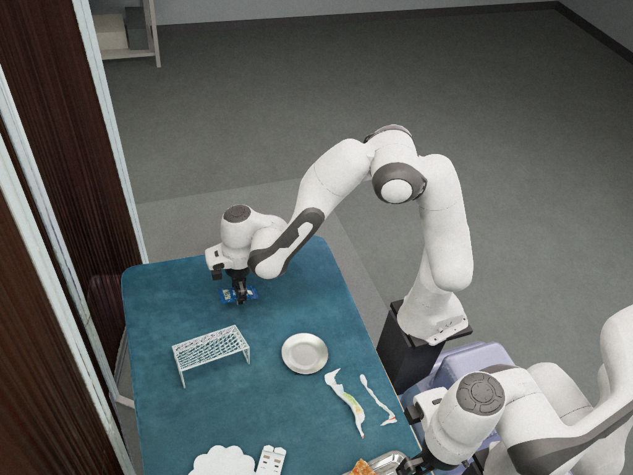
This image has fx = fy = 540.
sensor-to-long white slab near <271, 464> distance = 4.3ft
camera depth of the white mesh holder near <173, 349> = 4.8ft
the spot at pixel <123, 193> depth (from camera) = 7.3ft
the round disc near <300, 357> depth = 5.1ft
the spot at pixel <91, 289>-the spot at pixel <206, 449> closer to camera = the spot at pixel <206, 449>
the white bag near <352, 404> depth estimate = 4.7ft
the spot at pixel <340, 278> depth from viewpoint = 5.8ft
the spot at pixel <203, 344> distance from lens = 4.9ft
